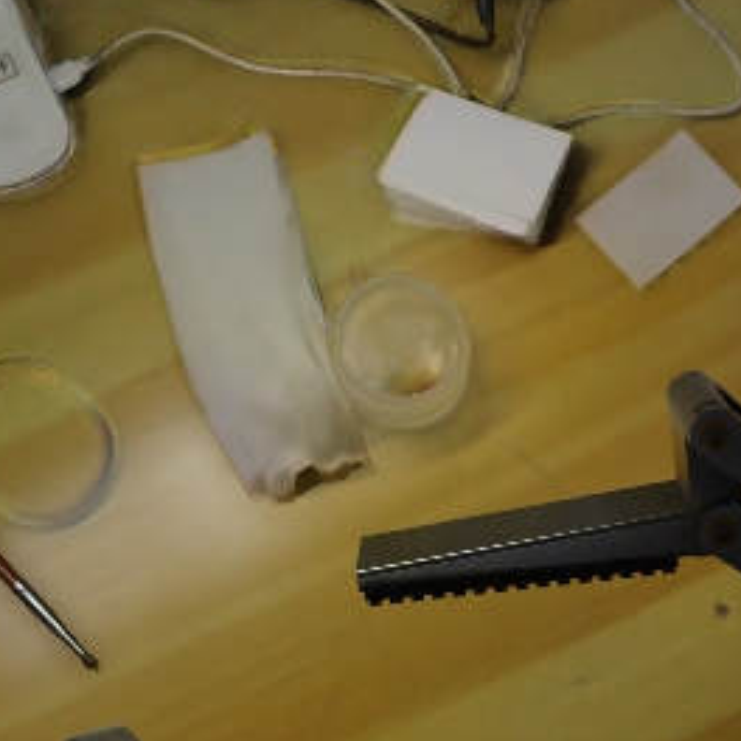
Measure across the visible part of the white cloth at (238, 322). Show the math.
Actual span: about 5.7 cm
Opposite edges: (177, 341), (319, 298)
Apparent span = sqrt((319 - 177)^2 + (341 - 298)^2) = 148 px
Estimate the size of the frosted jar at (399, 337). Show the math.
Actual span: about 5.9 cm
Opposite edges: (399, 272), (399, 428)
Apparent span = 428 - 272 = 156 px
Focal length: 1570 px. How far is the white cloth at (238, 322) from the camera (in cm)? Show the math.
Depth = focal length * actual span / apparent span = 1570 * 5.7 / 148 = 60.5 cm
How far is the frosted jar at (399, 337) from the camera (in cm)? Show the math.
Depth = focal length * actual span / apparent span = 1570 * 5.9 / 156 = 59.4 cm
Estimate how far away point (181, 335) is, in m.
0.606
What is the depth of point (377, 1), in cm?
65.2
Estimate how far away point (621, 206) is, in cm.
62.2
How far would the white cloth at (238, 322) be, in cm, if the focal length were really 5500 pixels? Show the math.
Depth = focal length * actual span / apparent span = 5500 * 5.7 / 148 = 211.8 cm
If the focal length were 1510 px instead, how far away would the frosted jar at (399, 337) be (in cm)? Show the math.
Depth = focal length * actual span / apparent span = 1510 * 5.9 / 156 = 57.1 cm
